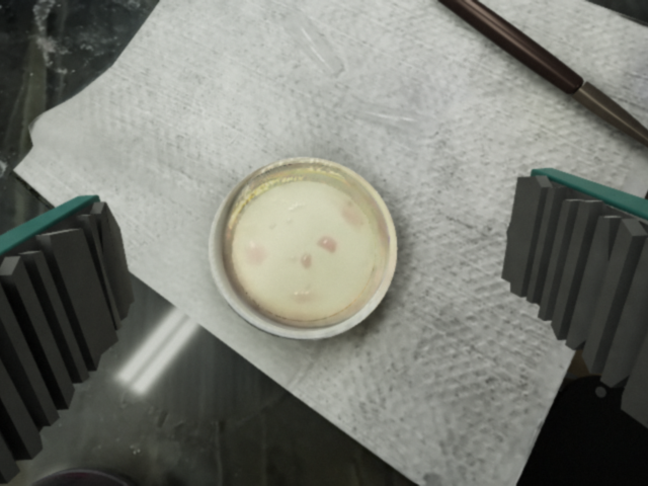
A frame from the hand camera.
which nearer the spot at (79, 4) vs the shallow round dish located at (308, 282): shallow round dish located at (308, 282)
the spot at (369, 367) distance from viewpoint (cm): 13
the brown handled brush located at (539, 60) camera depth (cm): 15
the spot at (75, 116) distance to camera (cm): 15
the spot at (611, 168) distance from viewpoint (cm): 15
depth at the spot at (514, 210) (cm): 8
proximity winner the spot at (114, 103) vs the spot at (539, 242): spot at (539, 242)
